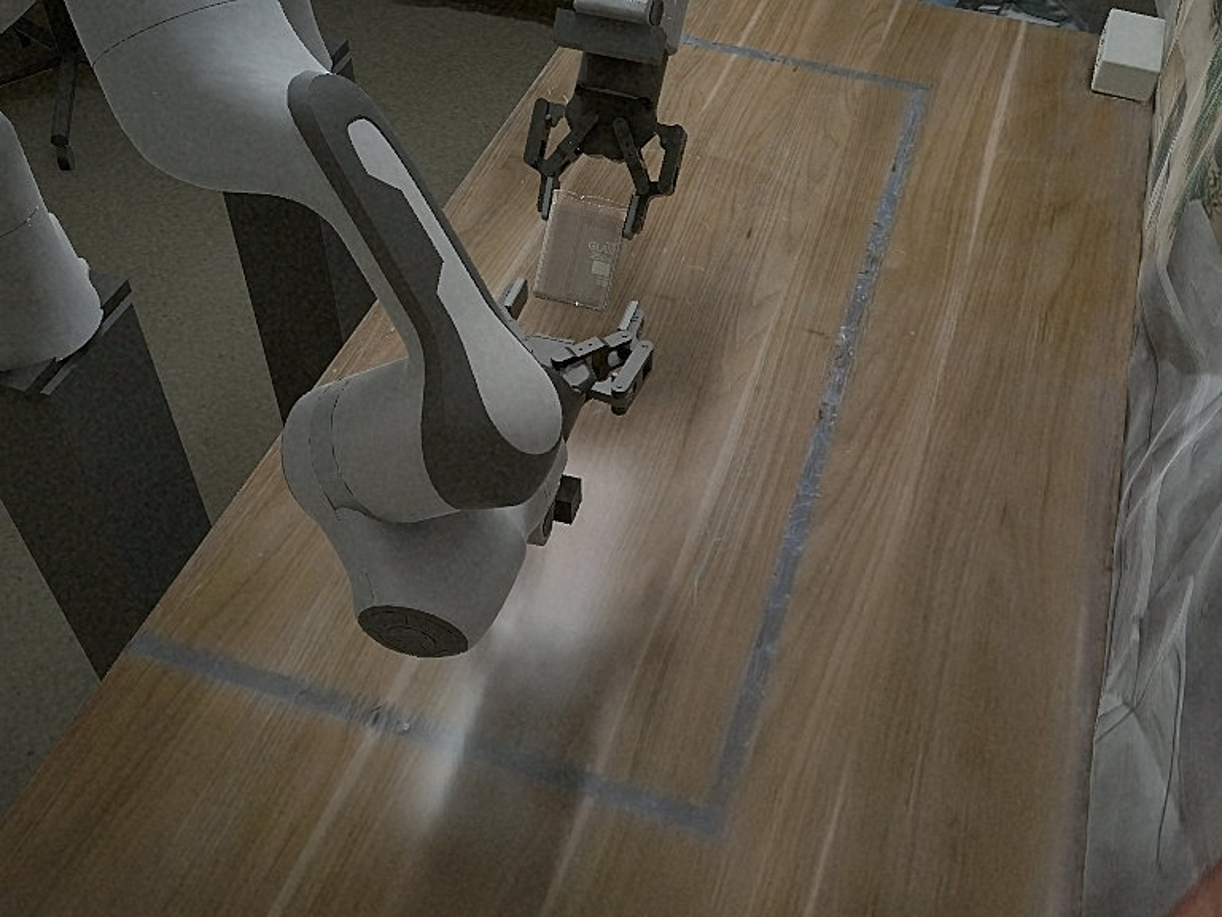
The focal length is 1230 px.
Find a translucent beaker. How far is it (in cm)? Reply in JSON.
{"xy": [578, 258], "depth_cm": 106.6}
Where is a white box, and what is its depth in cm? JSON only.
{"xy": [1136, 51], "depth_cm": 152.9}
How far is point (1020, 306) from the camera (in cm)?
127.8
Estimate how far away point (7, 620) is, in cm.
202.2
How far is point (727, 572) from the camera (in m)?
1.043
